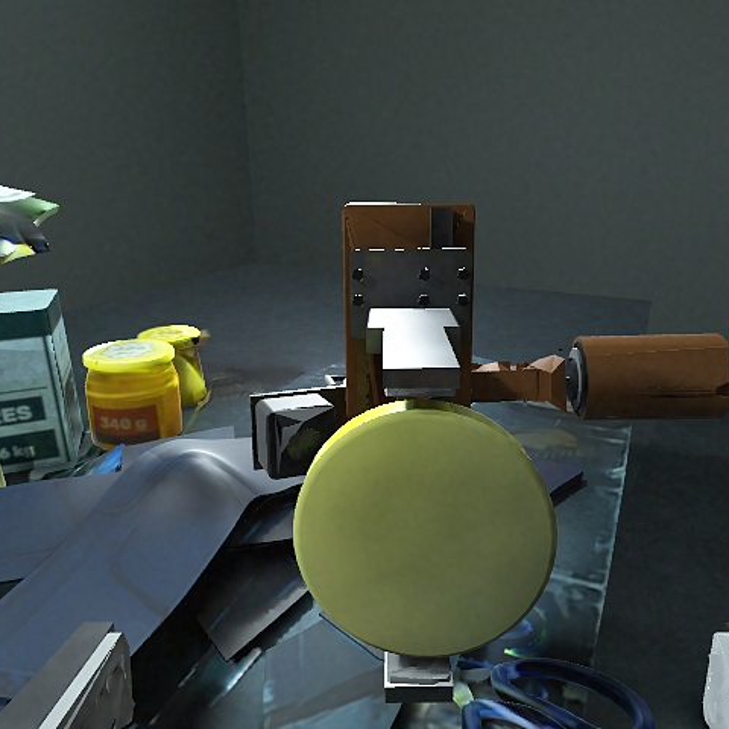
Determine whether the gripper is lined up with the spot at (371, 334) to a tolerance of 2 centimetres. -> No.
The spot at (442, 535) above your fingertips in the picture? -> Yes.
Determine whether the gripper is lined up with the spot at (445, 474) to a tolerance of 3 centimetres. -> Yes.
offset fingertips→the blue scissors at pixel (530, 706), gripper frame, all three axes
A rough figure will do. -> 7 centimetres right; 18 centimetres down; 19 centimetres forward.
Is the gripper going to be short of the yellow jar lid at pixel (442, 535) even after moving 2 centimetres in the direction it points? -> Yes.
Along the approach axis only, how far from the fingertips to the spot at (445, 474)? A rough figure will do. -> 4 centimetres.
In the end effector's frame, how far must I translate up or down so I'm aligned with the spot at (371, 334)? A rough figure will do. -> 4 centimetres up.
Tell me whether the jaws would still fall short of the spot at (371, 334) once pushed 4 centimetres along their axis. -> Yes.
